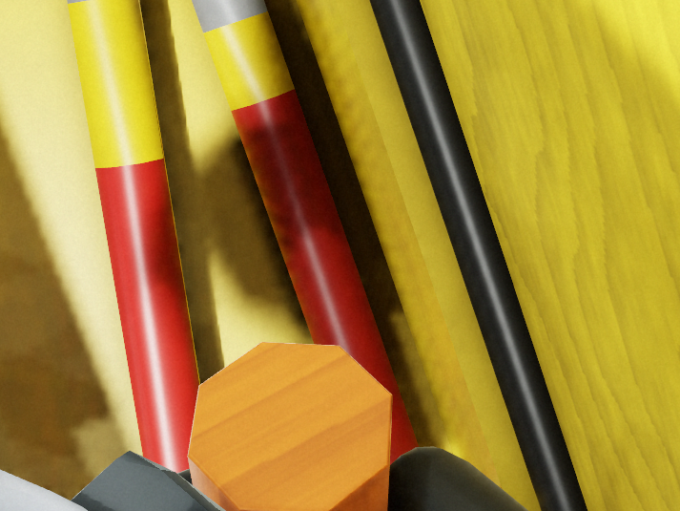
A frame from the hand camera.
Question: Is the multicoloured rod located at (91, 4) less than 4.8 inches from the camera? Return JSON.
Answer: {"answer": false}

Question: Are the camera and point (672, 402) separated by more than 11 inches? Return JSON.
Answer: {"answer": false}

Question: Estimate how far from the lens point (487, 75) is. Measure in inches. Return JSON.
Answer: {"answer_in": 5.4}

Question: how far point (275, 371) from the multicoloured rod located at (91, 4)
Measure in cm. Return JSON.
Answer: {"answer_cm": 9.8}

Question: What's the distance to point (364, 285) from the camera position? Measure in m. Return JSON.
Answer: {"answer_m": 0.220}

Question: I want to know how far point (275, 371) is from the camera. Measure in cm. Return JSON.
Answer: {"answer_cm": 11.3}

